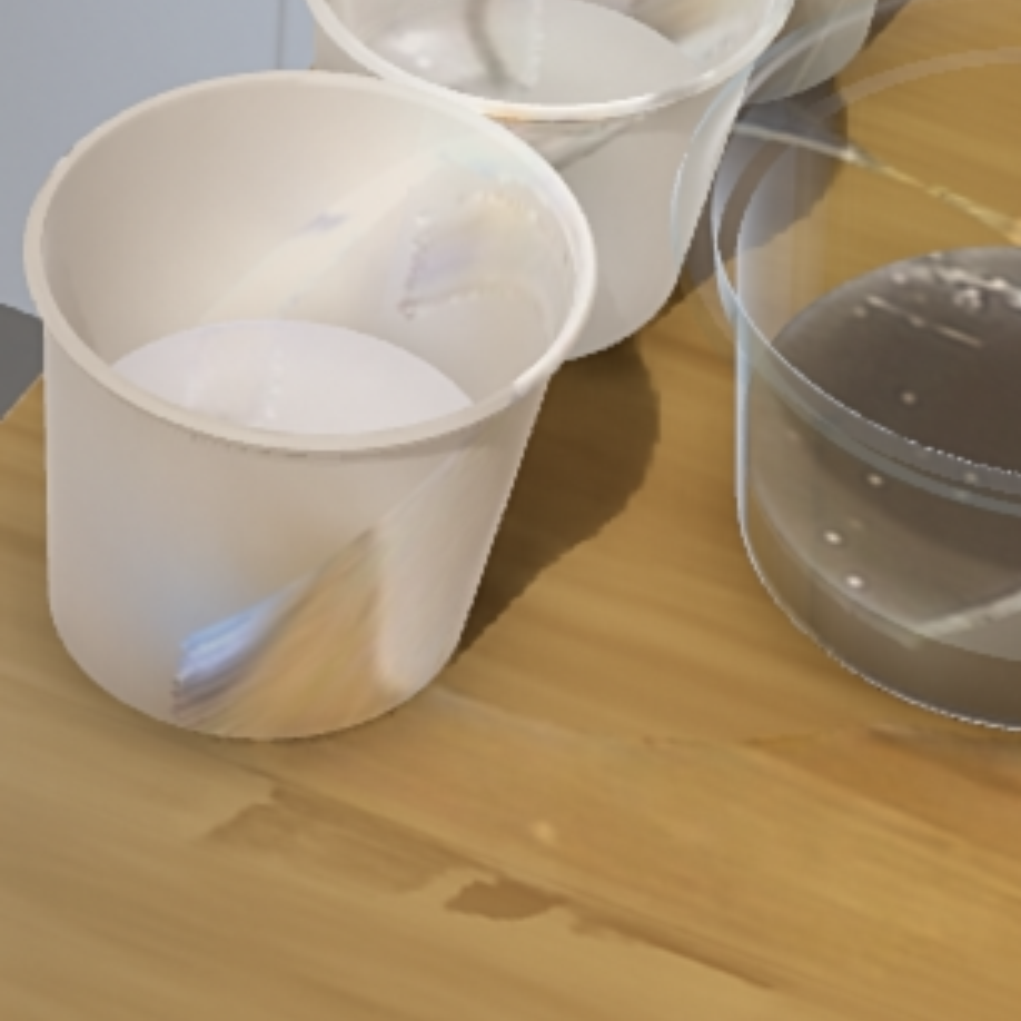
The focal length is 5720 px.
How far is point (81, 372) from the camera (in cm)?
66.2
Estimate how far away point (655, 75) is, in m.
0.752
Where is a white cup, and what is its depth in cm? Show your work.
Position in the image: (251, 482)
Edge pixels: (296, 70), (345, 726)
Apparent size = sqrt((345 - 296)^2 + (726 - 70)^2) = 658 px
Physical size ≈ 8.1 cm
Distance = focal length * physical size / apparent size = 5720 * 8.1 / 658 = 70.4 cm
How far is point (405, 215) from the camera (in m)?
0.705
